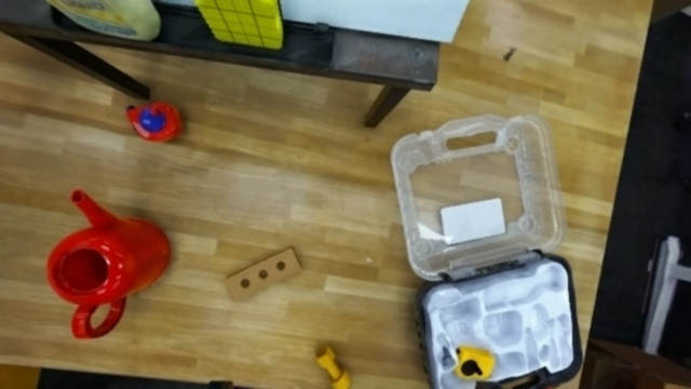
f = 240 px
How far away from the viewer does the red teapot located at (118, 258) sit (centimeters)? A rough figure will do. about 29 centimeters
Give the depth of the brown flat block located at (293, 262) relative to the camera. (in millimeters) about 391 millimeters
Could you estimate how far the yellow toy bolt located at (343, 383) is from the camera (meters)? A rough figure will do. about 0.39 meters
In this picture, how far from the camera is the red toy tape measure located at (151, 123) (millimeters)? about 340 millimeters
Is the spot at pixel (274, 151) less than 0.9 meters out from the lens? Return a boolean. true
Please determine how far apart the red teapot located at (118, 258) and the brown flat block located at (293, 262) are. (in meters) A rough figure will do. about 0.22 meters
